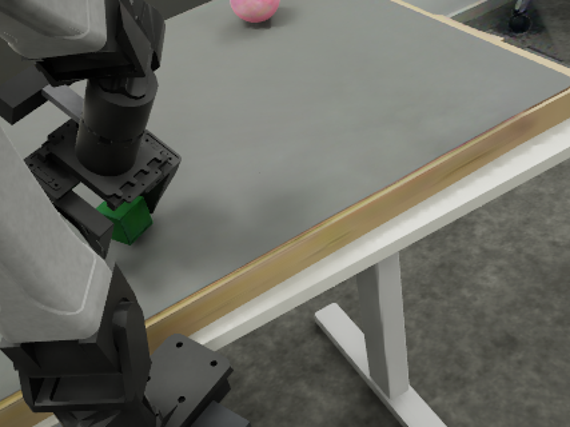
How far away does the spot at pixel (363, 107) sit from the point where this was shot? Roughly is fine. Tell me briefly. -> 85 cm.
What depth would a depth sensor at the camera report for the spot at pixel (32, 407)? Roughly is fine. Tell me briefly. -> It's roughly 47 cm from the lens.
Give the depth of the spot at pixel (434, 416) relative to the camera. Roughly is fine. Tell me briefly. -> 133 cm from the camera.
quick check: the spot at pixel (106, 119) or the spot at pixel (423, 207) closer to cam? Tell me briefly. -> Pretty sure it's the spot at pixel (106, 119).
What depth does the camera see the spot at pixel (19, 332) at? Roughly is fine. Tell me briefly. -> Depth: 42 cm.
